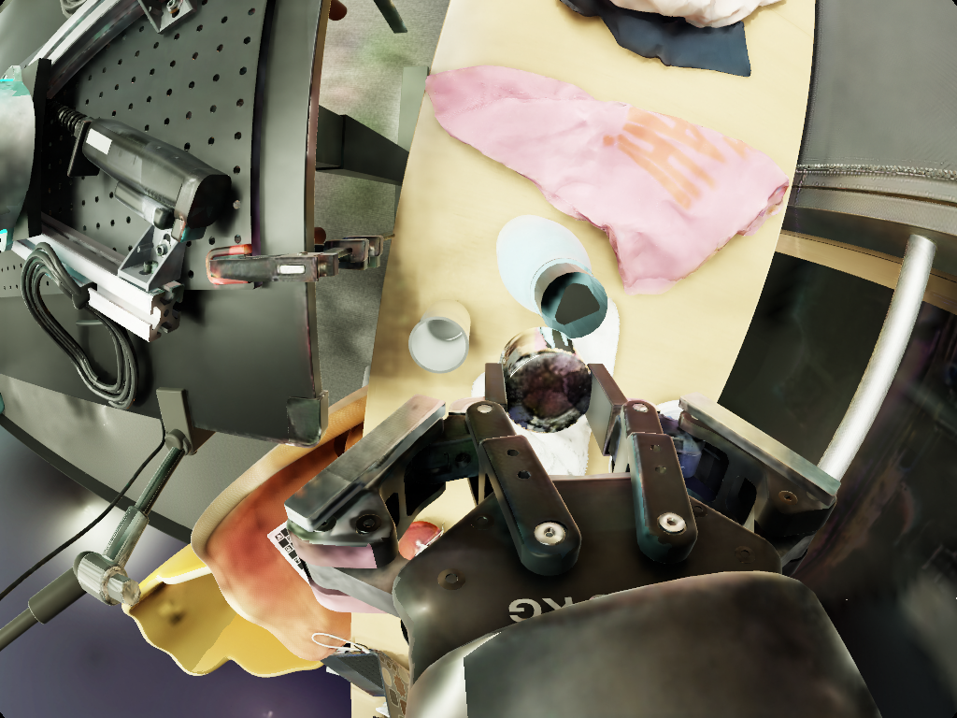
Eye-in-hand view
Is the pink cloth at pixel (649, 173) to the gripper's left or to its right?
Right
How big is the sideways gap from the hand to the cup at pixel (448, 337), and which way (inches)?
2.6 in to the left
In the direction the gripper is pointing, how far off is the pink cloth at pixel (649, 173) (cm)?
25.2 cm
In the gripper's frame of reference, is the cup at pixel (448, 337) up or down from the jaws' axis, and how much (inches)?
3.1 in down
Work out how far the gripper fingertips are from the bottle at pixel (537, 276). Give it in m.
0.067 m
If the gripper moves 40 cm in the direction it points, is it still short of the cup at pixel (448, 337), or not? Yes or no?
No
